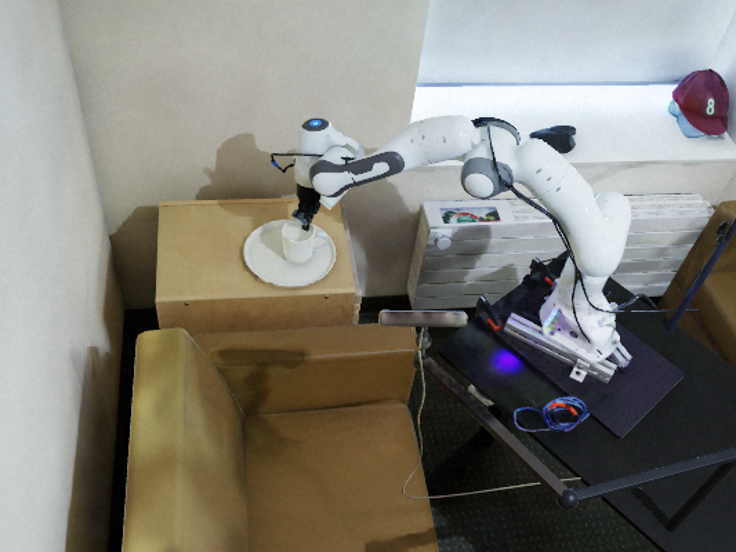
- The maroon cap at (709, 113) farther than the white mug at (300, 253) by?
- about 0.54 metres
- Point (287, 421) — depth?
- about 2.22 metres
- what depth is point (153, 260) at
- about 2.68 metres
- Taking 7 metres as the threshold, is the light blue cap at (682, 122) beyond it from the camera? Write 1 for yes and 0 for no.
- 0
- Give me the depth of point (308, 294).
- about 2.17 metres
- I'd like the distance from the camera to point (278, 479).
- about 2.09 metres
